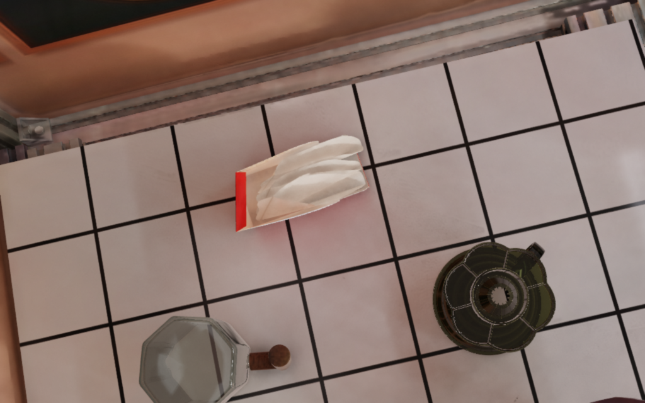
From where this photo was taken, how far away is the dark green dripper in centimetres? 65.4 centimeters.
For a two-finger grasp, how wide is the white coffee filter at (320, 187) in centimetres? About 2.9 centimeters.
